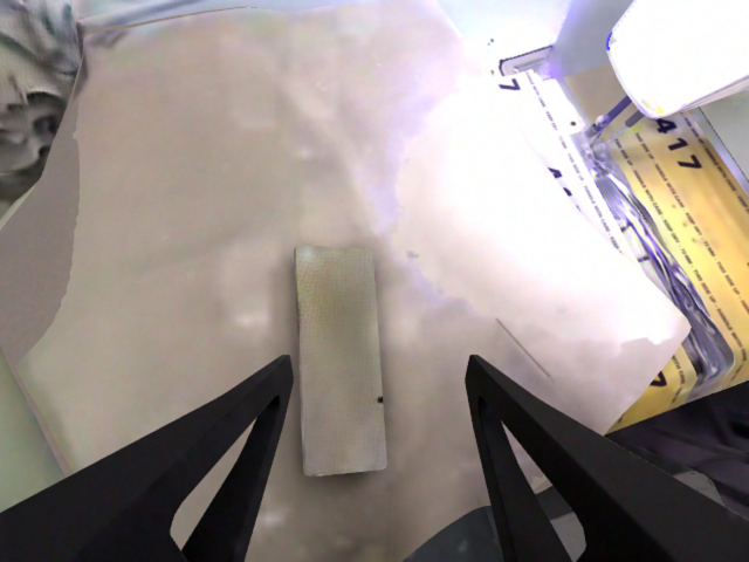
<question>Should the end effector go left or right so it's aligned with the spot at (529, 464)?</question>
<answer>right</answer>
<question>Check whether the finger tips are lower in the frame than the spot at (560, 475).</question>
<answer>no</answer>
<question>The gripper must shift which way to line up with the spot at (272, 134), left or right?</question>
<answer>left</answer>
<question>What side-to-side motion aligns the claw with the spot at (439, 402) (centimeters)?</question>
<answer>right 3.8</answer>
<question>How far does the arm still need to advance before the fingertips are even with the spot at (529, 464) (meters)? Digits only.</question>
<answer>0.023</answer>
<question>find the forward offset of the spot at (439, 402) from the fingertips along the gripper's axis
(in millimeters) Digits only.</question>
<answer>42</answer>
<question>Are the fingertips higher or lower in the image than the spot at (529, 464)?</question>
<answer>higher</answer>
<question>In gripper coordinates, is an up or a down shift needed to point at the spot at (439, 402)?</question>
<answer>down</answer>
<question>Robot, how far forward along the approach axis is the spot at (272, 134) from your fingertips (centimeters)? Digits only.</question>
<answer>16.9</answer>
